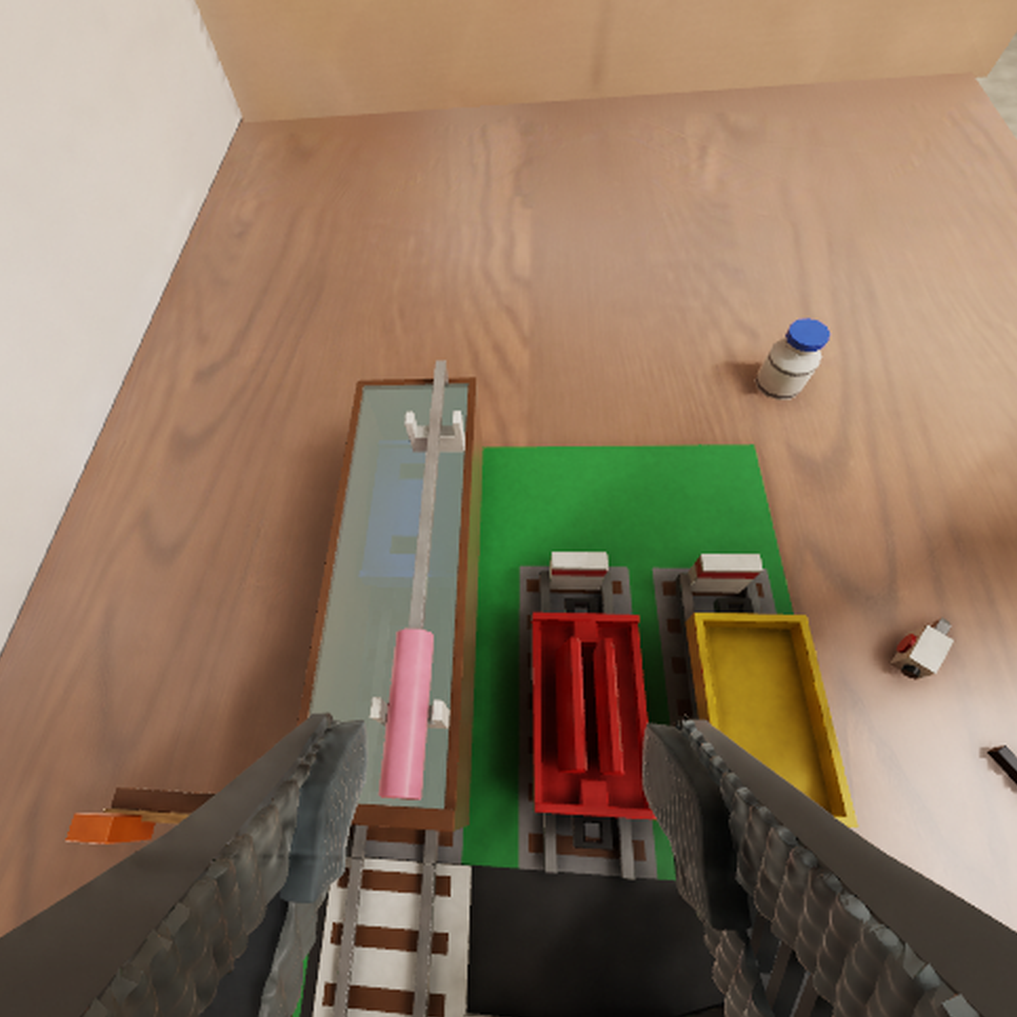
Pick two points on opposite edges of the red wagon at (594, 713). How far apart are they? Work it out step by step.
Real span ≈ 12.4 cm
Endpoints: (594, 597), (594, 848)
Span in pixels = 848 - 597 = 251 px
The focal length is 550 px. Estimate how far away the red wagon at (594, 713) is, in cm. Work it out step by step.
Depth = focal length · real span / span in pixels = 550 · 12.4 / 251 = 27.2 cm
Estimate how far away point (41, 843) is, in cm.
32.3
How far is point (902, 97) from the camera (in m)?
0.568
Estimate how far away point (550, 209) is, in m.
0.542
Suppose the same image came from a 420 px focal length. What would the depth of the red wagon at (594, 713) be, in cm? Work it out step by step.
Depth = focal length · real span / span in pixels = 420 · 12.4 / 251 = 20.7 cm
